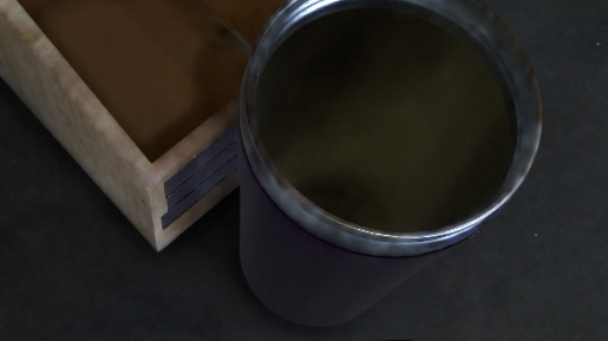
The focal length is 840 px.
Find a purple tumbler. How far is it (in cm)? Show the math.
Location: (351, 66)
Edge pixels: (239, 215), (508, 29)
Apparent size = √((508 - 239)² + (215 - 29)²) = 327 px
Physical size ≈ 10.1 cm
Distance from the camera = focal length × physical size / apparent size = 840 × 10.1 / 327 = 25.9 cm
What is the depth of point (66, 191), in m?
0.383
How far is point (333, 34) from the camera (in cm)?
26.7
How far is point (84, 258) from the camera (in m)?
0.372
